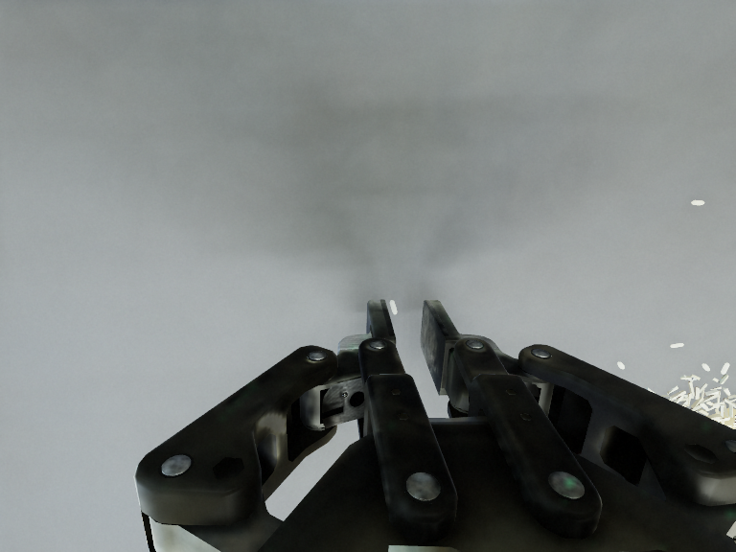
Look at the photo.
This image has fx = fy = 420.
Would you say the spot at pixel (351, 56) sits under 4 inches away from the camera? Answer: nope
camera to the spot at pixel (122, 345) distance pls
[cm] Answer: 18.3 centimeters from the camera.
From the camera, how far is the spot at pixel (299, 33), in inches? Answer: The camera is 6.0 inches from the spot at pixel (299, 33).
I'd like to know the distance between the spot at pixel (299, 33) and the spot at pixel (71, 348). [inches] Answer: 6.3 inches
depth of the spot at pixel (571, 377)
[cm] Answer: The spot at pixel (571, 377) sits about 11.5 centimeters away.
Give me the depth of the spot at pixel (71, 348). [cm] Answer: Around 18.2 centimeters.
